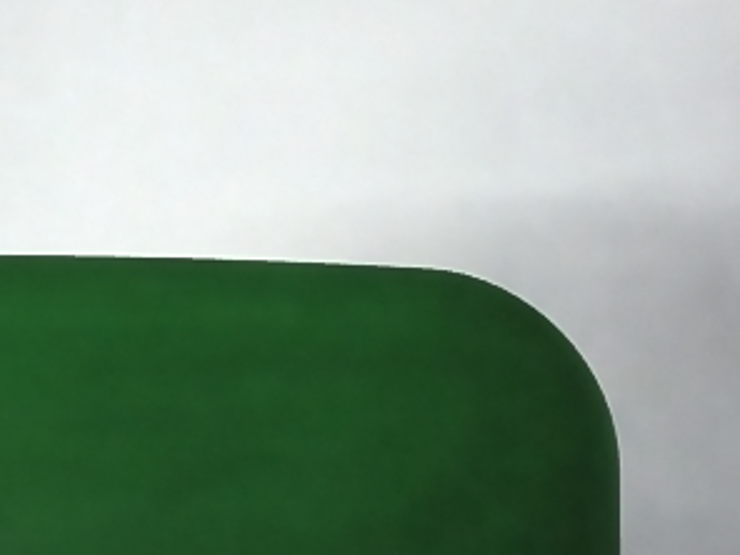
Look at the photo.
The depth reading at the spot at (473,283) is 0.10 meters.
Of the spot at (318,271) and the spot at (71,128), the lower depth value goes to the spot at (318,271).
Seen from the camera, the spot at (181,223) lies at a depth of 0.24 meters.
